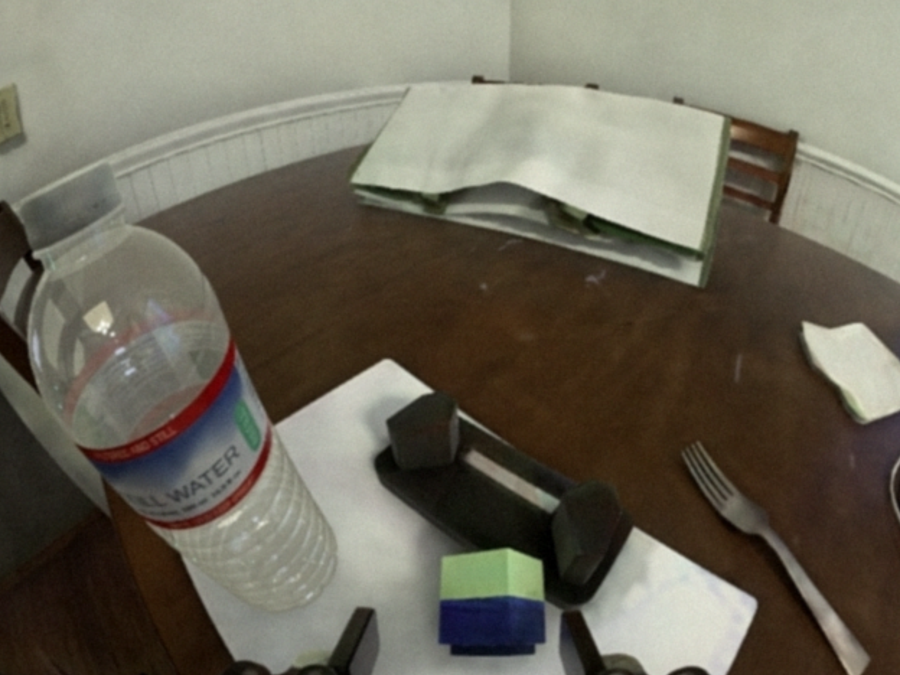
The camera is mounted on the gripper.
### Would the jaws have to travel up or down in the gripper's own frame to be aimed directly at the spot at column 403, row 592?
Down

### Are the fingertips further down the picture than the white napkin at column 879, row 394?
Yes

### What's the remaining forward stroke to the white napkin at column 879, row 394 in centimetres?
12.7 cm

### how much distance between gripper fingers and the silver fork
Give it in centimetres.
17.3 cm

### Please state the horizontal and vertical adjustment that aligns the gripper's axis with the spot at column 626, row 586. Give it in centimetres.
Right 7.8 cm, down 1.3 cm

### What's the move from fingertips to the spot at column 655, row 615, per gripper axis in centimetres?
Right 9.0 cm, down 2.5 cm, forward 2.5 cm

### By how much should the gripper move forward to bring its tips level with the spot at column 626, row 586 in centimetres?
3.9 cm

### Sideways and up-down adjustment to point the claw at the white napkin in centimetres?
Right 40.0 cm, up 5.9 cm

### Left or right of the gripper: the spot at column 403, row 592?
Left

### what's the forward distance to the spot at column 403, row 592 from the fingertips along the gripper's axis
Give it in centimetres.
3.9 cm

